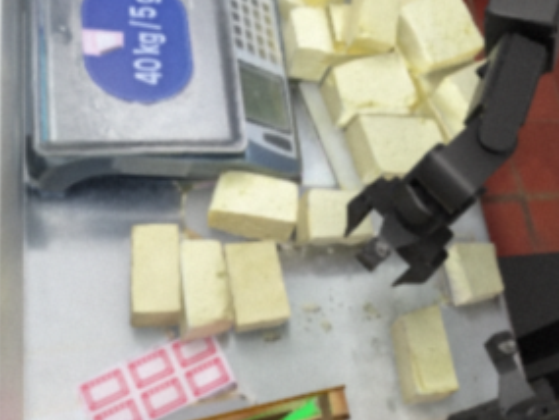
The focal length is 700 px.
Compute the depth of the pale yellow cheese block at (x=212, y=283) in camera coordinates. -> Approx. 89.4 centimeters.
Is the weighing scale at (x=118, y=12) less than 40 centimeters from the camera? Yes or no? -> No.
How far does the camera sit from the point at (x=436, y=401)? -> Approx. 95.0 centimeters.
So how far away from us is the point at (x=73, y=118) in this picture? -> Approx. 88.4 centimeters.
